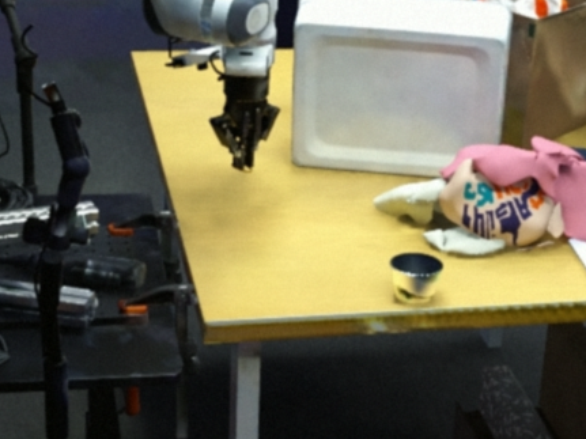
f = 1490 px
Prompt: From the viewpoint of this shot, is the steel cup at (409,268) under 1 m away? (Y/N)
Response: N

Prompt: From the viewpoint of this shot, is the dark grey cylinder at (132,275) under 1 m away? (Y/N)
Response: N

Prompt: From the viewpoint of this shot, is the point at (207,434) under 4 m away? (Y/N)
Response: Y

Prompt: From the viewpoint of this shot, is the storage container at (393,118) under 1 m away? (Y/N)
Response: N

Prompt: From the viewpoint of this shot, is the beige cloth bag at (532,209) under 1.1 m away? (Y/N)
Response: N

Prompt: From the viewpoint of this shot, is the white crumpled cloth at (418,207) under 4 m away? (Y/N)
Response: Y

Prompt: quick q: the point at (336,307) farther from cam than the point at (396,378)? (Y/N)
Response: N

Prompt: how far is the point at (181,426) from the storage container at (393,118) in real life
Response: approximately 0.72 m

